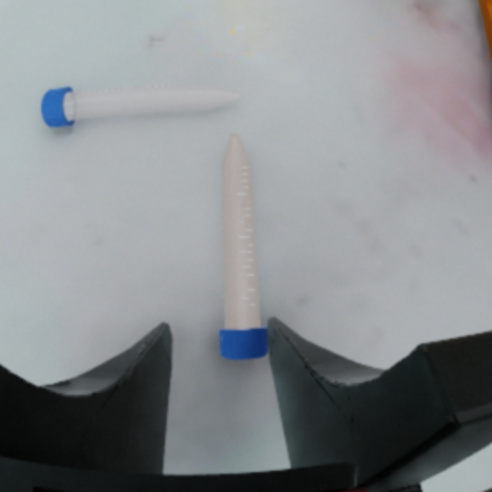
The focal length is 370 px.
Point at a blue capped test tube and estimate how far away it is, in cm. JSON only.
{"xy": [233, 218], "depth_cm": 15.7}
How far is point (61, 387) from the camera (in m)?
0.069
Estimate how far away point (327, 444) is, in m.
0.069
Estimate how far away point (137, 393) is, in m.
0.092
